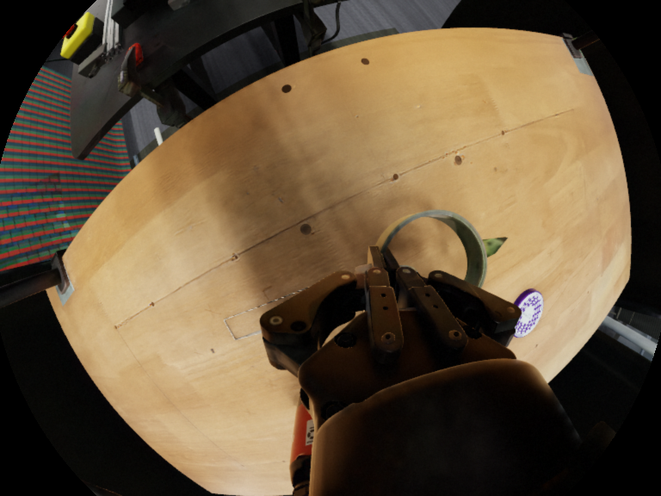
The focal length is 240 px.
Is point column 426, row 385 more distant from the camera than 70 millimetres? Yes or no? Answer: No
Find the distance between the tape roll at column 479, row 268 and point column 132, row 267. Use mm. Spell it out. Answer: Three hundred thirty-eight millimetres
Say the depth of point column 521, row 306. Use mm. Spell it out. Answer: Two hundred eleven millimetres
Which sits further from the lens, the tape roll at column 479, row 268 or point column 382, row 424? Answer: The tape roll at column 479, row 268
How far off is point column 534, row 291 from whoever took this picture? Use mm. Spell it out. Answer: Two hundred nine millimetres
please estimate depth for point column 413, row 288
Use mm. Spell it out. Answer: One hundred five millimetres
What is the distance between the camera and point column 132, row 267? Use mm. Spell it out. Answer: Two hundred millimetres
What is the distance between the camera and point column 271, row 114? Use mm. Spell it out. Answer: One hundred eighty-two millimetres
